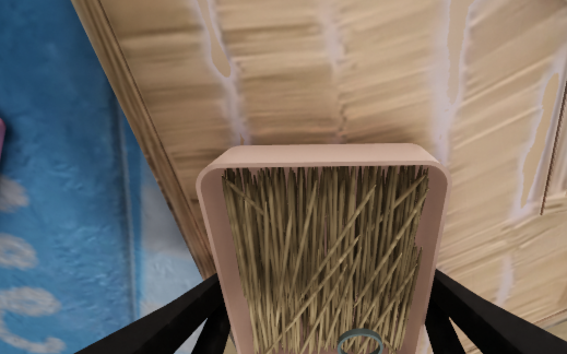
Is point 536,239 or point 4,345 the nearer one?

That's point 536,239.

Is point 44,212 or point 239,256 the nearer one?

That's point 239,256.

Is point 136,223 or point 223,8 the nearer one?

That's point 223,8.

